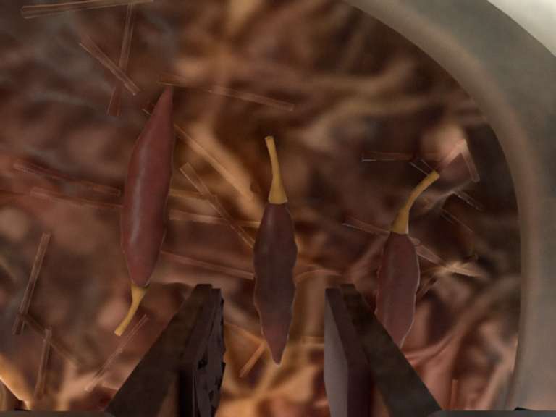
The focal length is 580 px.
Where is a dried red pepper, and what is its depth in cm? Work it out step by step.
Location: (273, 274)
Edge pixels: (252, 251), (297, 251)
Span in the image = 297 - 252 = 45 px
Physical span ≈ 1.0 cm
Depth = focal length · physical span / span in the image = 580 · 1.0 / 45 = 12.9 cm
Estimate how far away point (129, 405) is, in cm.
7.0
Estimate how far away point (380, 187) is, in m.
0.135
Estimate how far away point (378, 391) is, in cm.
7.5
